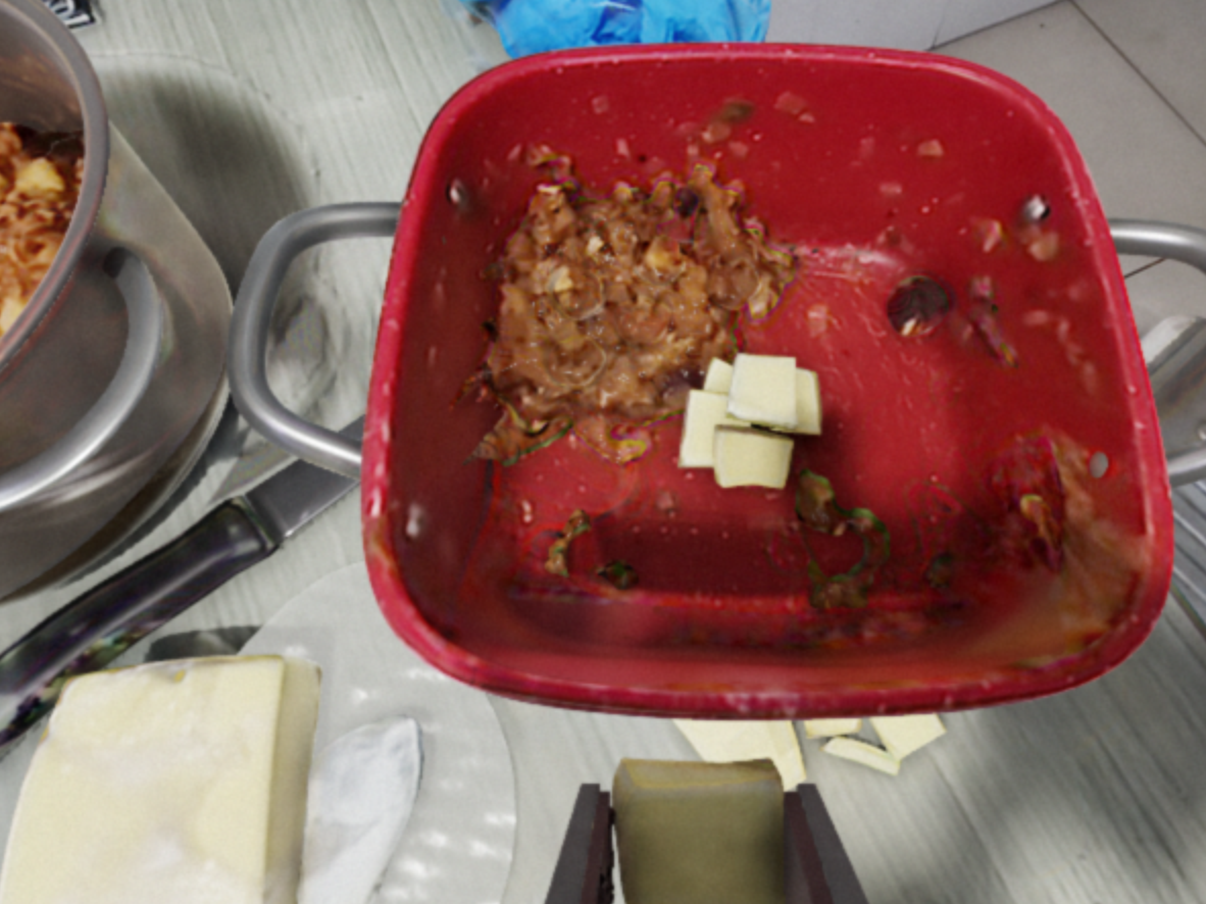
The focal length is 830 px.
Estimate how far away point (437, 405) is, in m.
0.29
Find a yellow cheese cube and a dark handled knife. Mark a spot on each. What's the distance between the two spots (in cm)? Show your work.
Yellow cheese cube: at (700, 833), depth ≈ 14.5 cm
Dark handled knife: at (1, 688), depth ≈ 30.4 cm
Difference in the image plane ≈ 25.3 cm
Depth difference = 30.4 − 14.5 = 15.9 cm
Straight-line distance = √(difference in the image plane² + depth difference²) = √(25.3² + 15.9²) = 29.9 cm
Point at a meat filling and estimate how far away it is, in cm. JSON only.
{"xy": [515, 368], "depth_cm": 34.6}
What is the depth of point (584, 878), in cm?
12.3
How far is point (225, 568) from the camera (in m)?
0.33
